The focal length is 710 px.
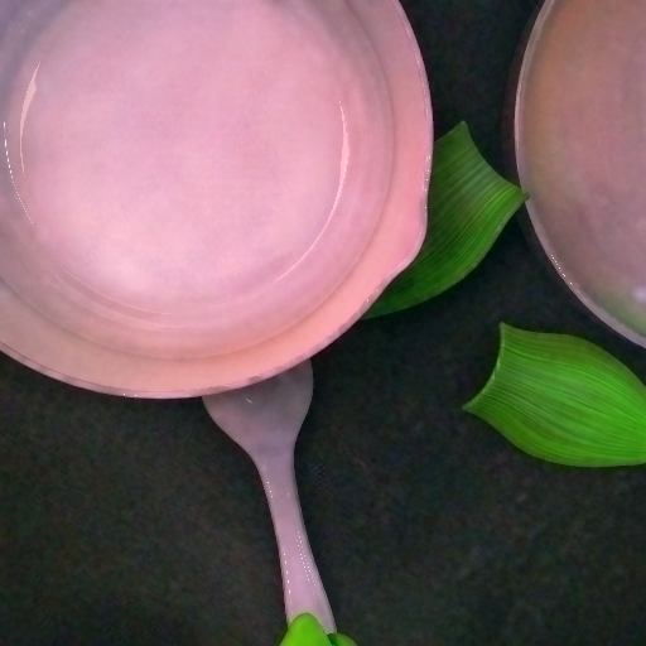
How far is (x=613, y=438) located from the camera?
18.7 cm

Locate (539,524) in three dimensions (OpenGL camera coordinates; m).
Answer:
(0.060, -0.056, -0.197)

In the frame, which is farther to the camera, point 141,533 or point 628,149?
point 141,533

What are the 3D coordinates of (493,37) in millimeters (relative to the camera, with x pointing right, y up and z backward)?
(44, 74, -184)

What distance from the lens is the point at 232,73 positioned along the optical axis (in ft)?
0.584

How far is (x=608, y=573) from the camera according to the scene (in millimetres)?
200

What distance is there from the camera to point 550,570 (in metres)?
0.199

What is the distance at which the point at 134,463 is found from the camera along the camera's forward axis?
0.619 feet

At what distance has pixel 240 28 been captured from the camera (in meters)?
0.177

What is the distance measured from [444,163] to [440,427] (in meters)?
0.070

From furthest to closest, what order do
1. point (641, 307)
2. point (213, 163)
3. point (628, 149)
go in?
point (213, 163) > point (641, 307) > point (628, 149)

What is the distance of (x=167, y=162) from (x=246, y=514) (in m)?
0.095

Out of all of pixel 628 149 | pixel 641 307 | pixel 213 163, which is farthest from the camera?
pixel 213 163

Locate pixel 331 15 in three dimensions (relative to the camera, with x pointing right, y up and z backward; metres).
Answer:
(0.002, 0.075, -0.173)

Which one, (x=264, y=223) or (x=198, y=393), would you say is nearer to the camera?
(x=198, y=393)

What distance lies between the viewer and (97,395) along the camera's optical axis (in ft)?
0.612

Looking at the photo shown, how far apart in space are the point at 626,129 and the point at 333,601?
0.140 meters

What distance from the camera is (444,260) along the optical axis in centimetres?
18.0

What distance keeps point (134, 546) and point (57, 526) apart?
0.021 m

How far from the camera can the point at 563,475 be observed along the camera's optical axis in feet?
0.644

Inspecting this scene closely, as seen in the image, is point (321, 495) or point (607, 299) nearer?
point (607, 299)

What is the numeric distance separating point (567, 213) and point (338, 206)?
0.056 m

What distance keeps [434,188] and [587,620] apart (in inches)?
5.08
